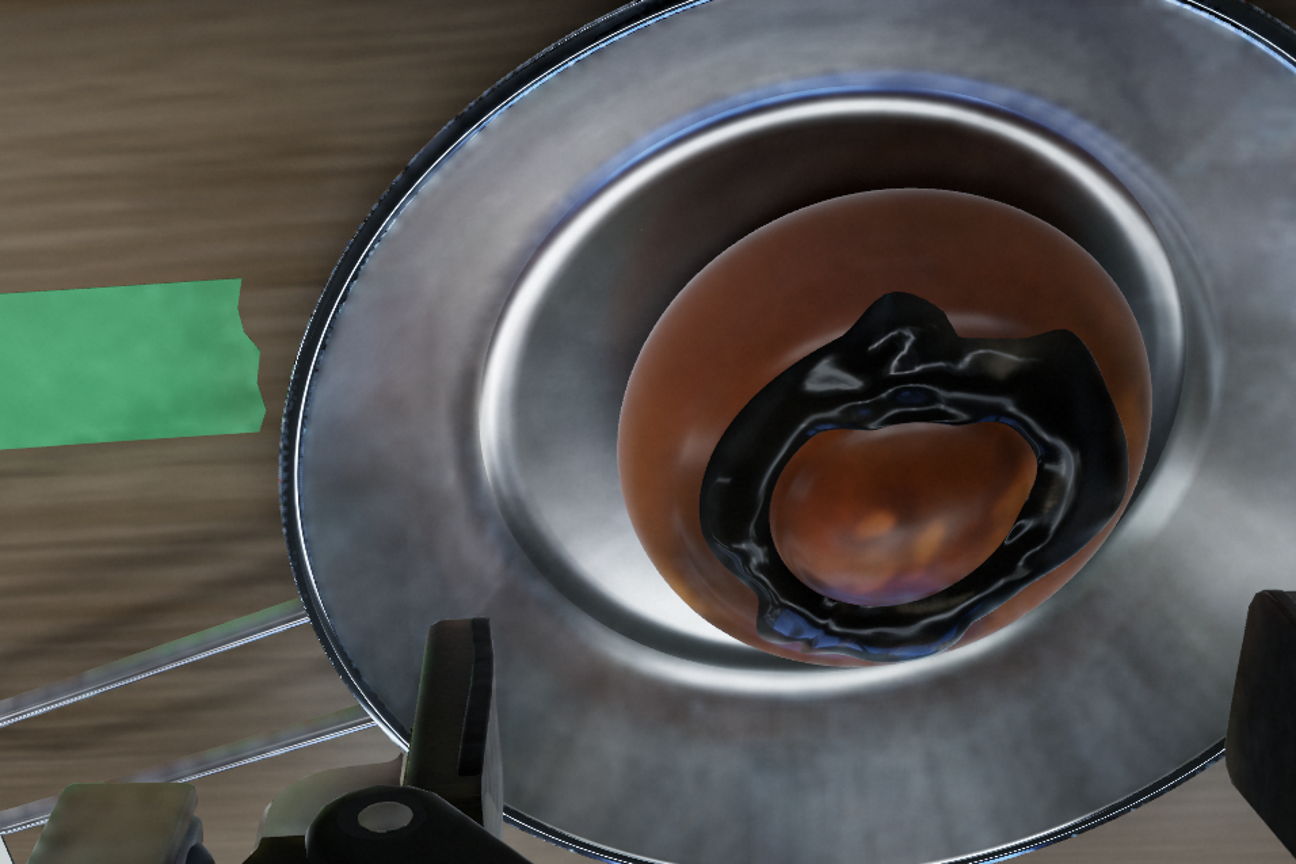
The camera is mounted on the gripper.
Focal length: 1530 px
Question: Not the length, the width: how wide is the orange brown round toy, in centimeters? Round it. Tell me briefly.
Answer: 6 cm wide.

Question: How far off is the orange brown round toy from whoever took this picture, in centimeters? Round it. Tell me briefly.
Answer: I'd say 17 cm.

